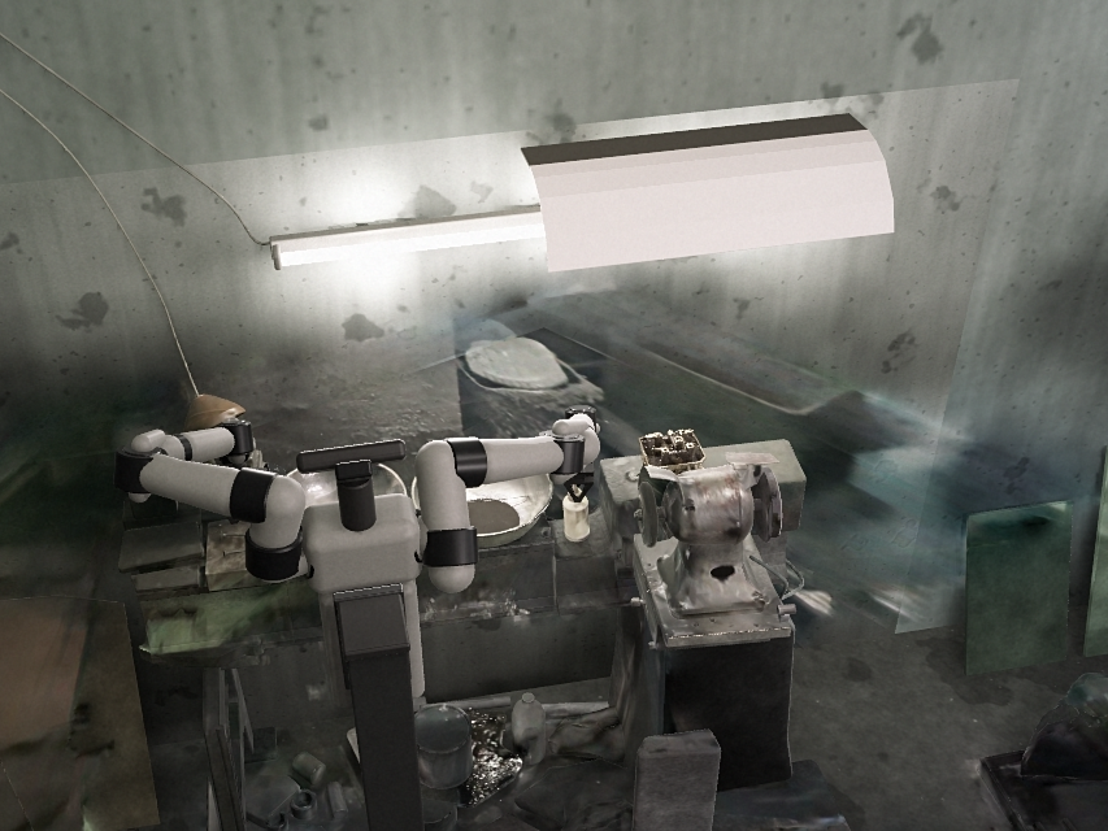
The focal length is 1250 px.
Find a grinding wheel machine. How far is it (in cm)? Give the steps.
Position in the image: (712, 584)
Endpoints: (708, 468), (721, 615)
Size in pixels = √((721 − 708)² + (615 − 468)²) = 148 px
Actual size ≈ 30.3 cm
Depth = focal length × actual size ÷ size in pixels = 1250 × 30.3 ÷ 148 = 255.9 cm
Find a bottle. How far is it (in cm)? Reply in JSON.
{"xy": [530, 735], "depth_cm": 326.4}
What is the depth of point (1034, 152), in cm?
282.0
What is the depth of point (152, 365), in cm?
277.2
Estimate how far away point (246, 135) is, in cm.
250.8
